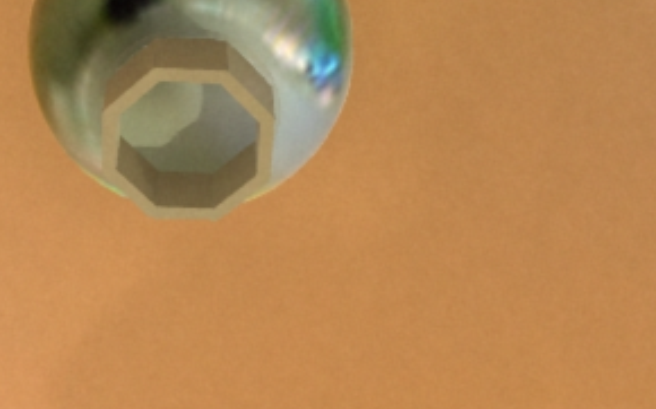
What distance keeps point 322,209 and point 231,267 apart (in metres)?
0.019

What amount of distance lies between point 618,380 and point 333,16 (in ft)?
0.417

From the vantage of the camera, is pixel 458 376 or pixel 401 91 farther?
pixel 458 376

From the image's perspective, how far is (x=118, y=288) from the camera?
230 mm

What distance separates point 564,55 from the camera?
21.3 cm

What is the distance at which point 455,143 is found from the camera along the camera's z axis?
22.0cm

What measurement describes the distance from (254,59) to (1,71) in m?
0.083

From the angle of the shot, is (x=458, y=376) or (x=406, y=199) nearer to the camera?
(x=406, y=199)

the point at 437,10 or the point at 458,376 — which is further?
the point at 458,376

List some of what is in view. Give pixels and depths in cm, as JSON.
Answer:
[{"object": "small bottle", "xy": [195, 59], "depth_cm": 13.1}]

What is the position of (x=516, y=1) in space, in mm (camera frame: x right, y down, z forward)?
(28, -31, 208)

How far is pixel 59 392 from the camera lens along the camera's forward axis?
24.1cm

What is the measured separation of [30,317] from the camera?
9.12 inches

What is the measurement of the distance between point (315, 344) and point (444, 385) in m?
0.026

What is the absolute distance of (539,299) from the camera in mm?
237

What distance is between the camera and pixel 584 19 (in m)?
0.210

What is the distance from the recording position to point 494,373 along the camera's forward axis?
0.805ft

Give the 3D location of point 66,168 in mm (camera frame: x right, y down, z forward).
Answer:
(-43, -6, 217)
